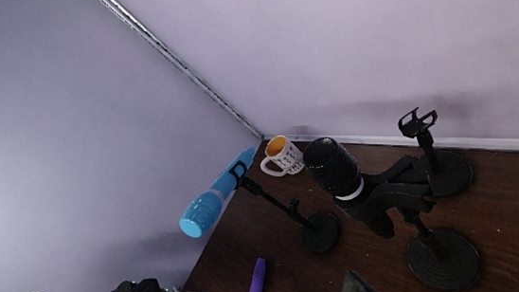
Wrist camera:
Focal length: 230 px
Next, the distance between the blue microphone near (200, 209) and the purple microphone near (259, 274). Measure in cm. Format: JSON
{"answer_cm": 42.3}
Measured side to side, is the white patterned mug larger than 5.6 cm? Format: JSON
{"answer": true}
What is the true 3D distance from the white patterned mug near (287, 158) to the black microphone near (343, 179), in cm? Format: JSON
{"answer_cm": 52.9}
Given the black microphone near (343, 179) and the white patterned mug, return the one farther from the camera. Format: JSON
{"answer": "white patterned mug"}
